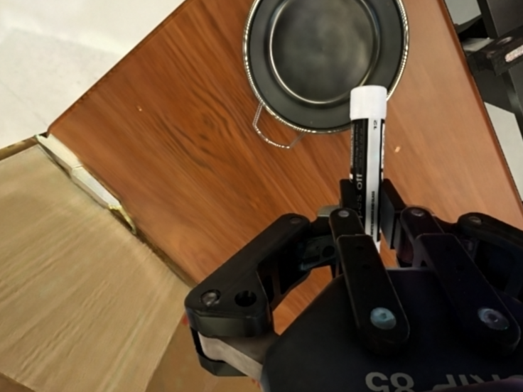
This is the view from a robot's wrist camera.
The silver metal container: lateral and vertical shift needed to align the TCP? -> 2.4cm to the left and 8.0cm up.
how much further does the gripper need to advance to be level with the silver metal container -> Around 10.8cm.
